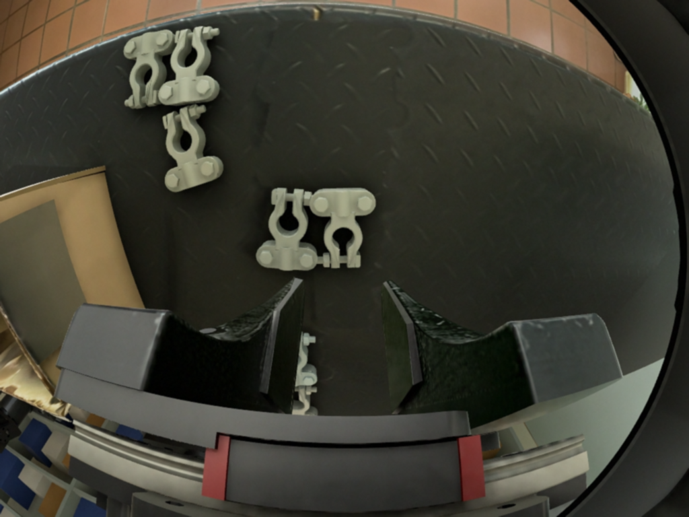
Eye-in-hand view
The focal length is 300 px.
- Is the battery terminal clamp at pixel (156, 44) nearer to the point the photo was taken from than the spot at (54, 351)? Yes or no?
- No.
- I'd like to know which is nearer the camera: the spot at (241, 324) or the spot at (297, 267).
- The spot at (241, 324).
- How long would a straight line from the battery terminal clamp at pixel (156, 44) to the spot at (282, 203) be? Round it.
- 16 centimeters.
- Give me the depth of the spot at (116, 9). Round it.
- 76 centimeters.
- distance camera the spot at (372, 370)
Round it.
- 29 centimeters.
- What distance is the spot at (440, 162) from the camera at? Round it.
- 22 centimeters.
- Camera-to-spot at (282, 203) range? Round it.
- 21 centimeters.
